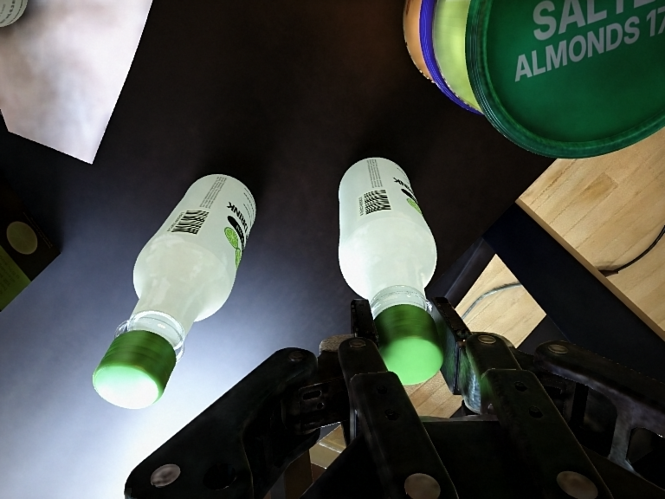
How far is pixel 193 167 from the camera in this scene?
0.922ft

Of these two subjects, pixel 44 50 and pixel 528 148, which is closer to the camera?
pixel 528 148

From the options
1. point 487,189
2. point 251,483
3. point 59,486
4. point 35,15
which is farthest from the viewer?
point 59,486

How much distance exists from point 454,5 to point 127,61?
193mm

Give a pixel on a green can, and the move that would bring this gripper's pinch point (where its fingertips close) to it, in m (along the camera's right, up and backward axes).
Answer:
[448, 27], offset (0.018, 0.114, 0.012)

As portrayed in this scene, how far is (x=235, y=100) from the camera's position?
10.22 inches

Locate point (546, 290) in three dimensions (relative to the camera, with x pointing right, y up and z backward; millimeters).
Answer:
(138, -26, -266)

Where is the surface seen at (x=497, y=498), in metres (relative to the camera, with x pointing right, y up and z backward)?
(0.029, -0.044, -0.074)

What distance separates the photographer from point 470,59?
133 millimetres

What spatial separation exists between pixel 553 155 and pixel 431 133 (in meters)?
0.131

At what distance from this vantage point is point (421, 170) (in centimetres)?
28.4

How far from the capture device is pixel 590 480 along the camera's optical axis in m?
0.069

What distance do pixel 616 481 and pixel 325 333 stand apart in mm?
288

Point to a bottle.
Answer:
(390,217)

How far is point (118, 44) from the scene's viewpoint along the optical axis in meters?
0.239

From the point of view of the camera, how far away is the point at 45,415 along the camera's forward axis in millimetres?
405

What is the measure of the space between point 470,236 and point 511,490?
0.253 m

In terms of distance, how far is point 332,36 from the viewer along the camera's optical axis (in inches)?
9.55

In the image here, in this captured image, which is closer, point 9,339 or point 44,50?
point 44,50
